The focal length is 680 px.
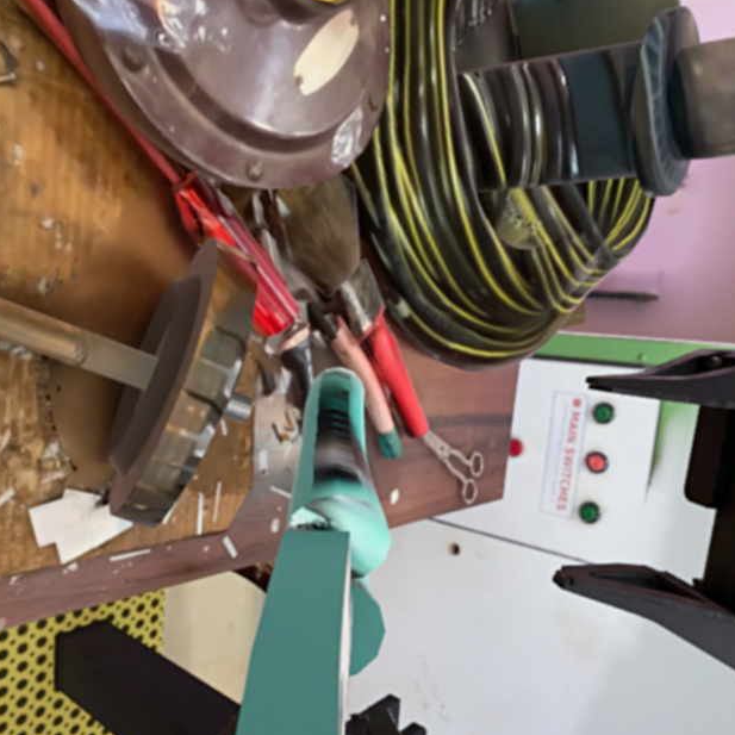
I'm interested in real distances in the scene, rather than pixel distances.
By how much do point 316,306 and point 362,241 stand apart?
60 millimetres

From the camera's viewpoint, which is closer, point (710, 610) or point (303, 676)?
point (303, 676)

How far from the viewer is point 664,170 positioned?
430mm

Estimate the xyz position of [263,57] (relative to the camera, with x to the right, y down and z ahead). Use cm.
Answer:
(-4.7, -13.8, 31.3)

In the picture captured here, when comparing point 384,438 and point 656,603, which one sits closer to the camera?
point 656,603

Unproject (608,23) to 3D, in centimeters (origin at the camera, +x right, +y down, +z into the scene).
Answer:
(18.4, -26.3, 54.6)

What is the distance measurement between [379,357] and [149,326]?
7.19 inches

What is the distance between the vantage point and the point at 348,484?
0.411 ft

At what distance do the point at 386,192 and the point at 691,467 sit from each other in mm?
243

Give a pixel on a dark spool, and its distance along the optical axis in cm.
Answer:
(628, 119), 41.8 cm

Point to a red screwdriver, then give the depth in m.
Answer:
(210, 211), 0.347 m

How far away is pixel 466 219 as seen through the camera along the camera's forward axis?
462mm

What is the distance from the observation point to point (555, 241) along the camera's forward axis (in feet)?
1.704

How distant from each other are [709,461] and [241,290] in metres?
0.221

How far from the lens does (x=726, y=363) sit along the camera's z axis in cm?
29.0

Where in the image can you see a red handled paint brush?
[318,217]

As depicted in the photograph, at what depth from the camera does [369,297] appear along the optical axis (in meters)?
0.450

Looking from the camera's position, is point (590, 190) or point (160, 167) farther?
point (590, 190)

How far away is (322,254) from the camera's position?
40.8 centimetres

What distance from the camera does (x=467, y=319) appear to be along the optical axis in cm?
53.4
